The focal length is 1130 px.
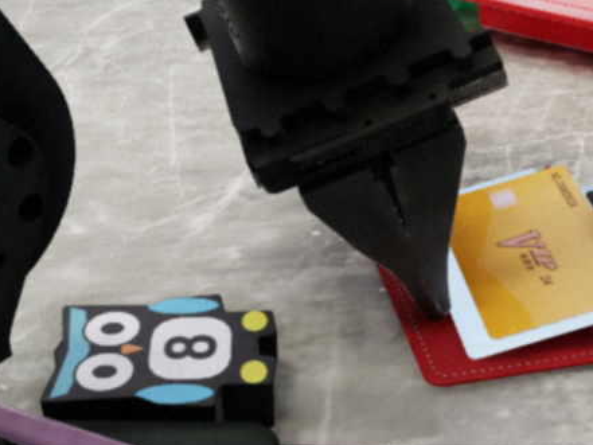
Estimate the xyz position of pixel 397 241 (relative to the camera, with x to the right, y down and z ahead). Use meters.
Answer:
(0.032, 0.006, 0.357)

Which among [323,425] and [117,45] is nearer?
[323,425]

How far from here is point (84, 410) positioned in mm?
338

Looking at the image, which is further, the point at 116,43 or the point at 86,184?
the point at 116,43

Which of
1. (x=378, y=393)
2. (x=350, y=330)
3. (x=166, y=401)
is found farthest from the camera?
(x=350, y=330)

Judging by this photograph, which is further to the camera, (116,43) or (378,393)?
(116,43)

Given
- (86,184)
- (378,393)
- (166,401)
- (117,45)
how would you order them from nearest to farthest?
(166,401), (378,393), (86,184), (117,45)

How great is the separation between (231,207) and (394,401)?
130 millimetres

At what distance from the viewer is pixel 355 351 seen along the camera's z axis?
382 millimetres

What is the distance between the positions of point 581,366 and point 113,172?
0.707 feet

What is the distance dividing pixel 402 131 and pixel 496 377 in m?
0.09

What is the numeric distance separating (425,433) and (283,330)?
0.225 ft

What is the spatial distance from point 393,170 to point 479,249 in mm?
89

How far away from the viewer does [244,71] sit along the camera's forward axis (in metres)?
0.35

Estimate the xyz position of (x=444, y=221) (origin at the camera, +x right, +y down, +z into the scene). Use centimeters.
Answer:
(4.7, 0.0, 35.5)

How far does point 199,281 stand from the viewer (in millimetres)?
416

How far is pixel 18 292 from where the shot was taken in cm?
24.5

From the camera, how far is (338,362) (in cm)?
37.7

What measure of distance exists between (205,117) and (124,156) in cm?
4.8

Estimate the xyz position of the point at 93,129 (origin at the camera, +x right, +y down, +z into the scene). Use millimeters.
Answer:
(-91, -42, 514)

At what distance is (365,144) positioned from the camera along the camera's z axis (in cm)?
33.0

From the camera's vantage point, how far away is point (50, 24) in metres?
0.61

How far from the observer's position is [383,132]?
0.33 meters
